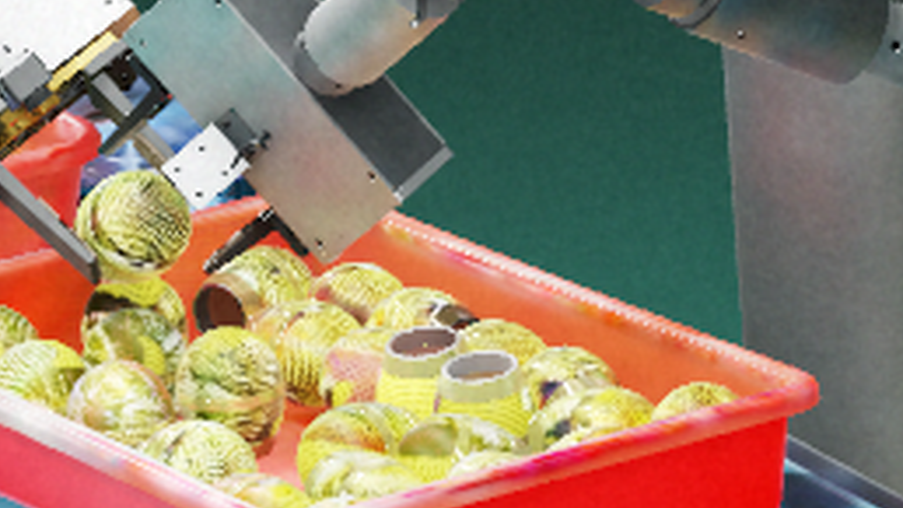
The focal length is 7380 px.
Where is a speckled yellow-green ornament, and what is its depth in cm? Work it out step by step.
Pixel: (138, 232)
Edges: (109, 175), (160, 272)
Size in the image = √((160 − 109)² + (272 − 175)²) = 110 px
Actual size ≈ 5.5 cm
Depth = focal length × actual size / size in the image = 7380 × 5.5 / 110 = 369.0 cm
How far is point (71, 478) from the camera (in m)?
3.618
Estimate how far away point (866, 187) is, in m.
4.077
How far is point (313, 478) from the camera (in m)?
3.557
